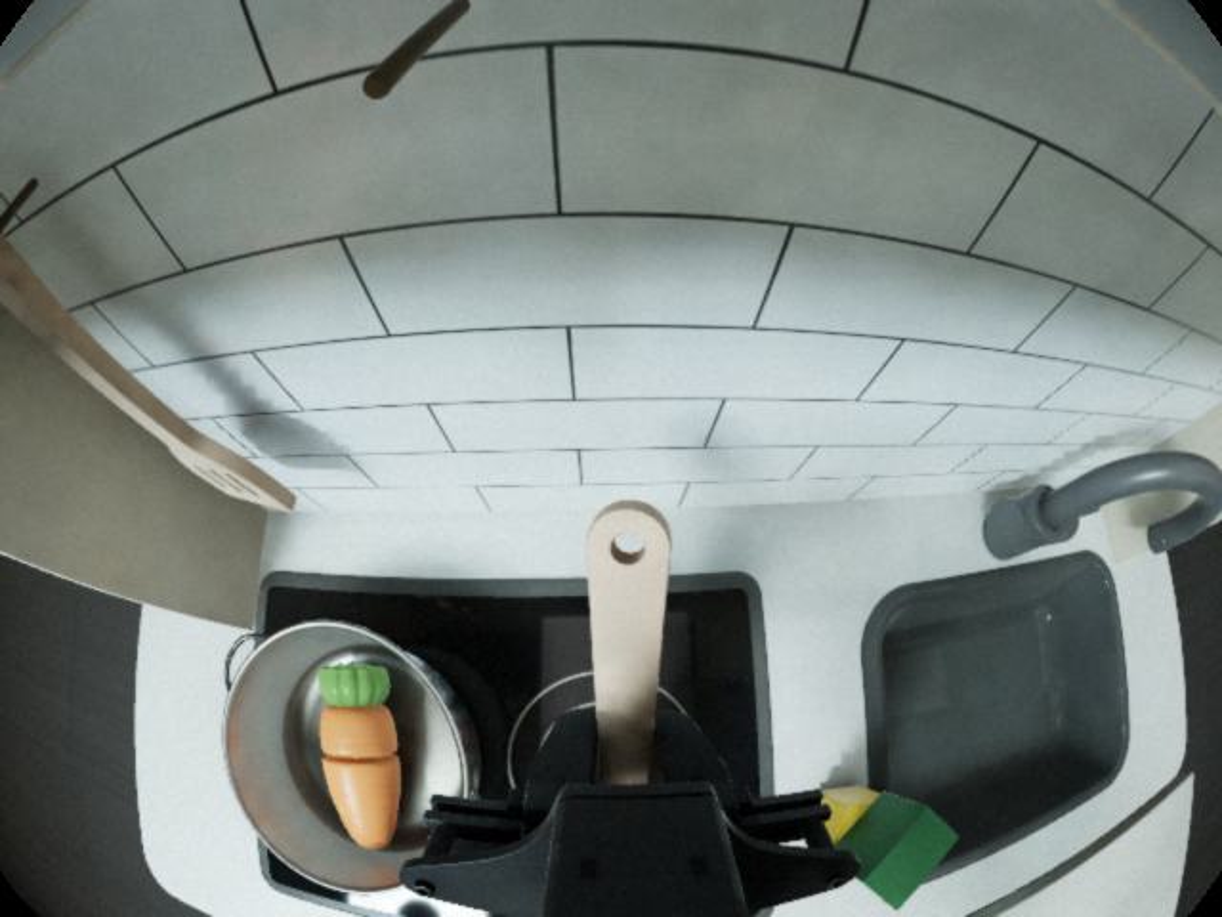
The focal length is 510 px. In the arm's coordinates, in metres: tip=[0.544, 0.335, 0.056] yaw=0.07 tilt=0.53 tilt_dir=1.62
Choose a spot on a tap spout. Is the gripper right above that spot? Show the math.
Tap spout: at (1125, 480)
Where the gripper would land: (617, 714)
Error right in the image ~ 0.245 m
Error up in the image ~ 0.075 m
Image right, in the arm's axes = (cos(yaw), sin(yaw)) = (cos(0.07), sin(0.07)) = (0.998, 0.070)
Image up, in the arm's axes = (-sin(yaw), cos(yaw)) = (-0.070, 0.998)
Move = error right * image right + error up * image up = 0.245 * (0.998, 0.070) + 0.075 * (-0.070, 0.998) = (0.239, 0.092) m
Goal = tip + move = (0.544, 0.335) + (0.239, 0.092) = (0.783, 0.427) m
Length of the move = sqrt(0.239**2 + 0.092**2) = 0.256 m
Lined up (within 0.02 m)? 0.256 >= 0.02, so no
